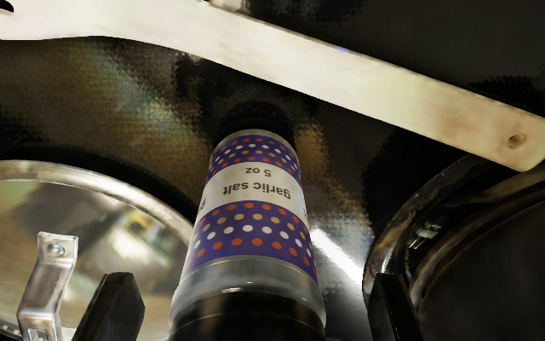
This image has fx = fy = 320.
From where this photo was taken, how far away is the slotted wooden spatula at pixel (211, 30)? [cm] 12 cm
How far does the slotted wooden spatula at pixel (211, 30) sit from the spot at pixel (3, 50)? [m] 0.09 m
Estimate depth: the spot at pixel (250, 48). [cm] 13 cm
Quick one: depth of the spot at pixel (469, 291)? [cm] 16 cm
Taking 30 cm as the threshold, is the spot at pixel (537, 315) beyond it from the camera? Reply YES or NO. NO
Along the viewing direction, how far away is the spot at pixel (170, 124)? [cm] 15 cm
